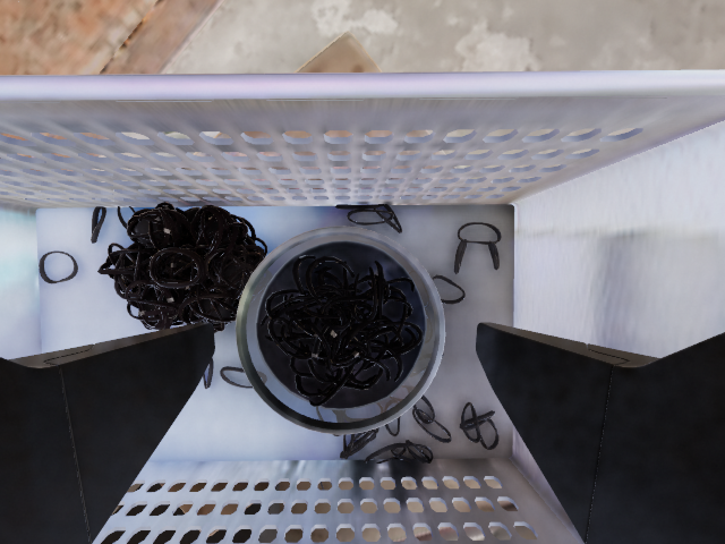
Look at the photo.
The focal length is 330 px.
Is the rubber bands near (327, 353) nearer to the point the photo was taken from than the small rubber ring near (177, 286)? yes
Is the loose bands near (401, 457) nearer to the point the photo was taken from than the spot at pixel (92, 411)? no
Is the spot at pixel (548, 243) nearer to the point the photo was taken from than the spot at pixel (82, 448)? no
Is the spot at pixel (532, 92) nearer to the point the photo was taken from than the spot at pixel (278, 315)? yes
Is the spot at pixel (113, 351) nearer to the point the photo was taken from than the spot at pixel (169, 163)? yes
